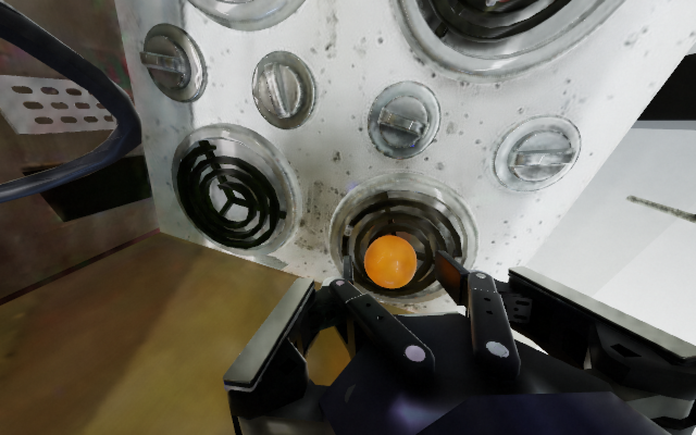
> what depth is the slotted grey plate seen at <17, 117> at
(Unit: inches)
4.1 in.
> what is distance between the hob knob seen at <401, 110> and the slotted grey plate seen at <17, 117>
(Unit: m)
0.207 m.
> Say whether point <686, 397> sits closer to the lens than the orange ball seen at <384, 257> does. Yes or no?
Yes.
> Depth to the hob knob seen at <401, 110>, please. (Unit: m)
0.149 m.
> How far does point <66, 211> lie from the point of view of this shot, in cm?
17.4 cm.
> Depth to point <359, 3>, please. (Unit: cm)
13.9 cm.
